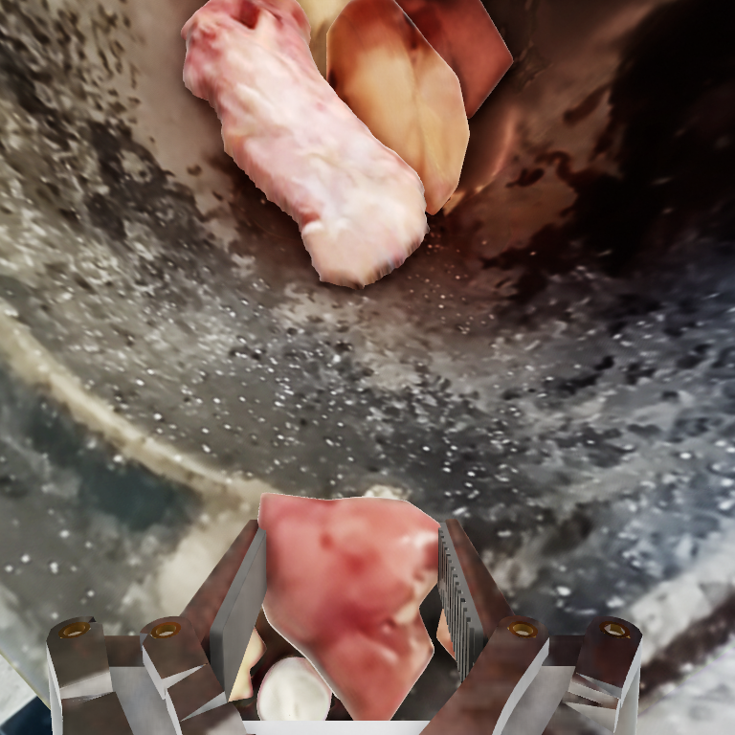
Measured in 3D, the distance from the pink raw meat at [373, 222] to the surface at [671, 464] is 204 millimetres.
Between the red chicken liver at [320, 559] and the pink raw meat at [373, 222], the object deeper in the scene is the pink raw meat.
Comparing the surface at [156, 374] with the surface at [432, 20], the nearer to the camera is the surface at [156, 374].
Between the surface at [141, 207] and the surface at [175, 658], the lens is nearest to the surface at [175, 658].
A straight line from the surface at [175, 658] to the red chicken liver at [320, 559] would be 74 millimetres long.
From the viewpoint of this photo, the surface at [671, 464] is 219 millimetres away.
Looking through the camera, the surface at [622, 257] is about 319 millimetres away.
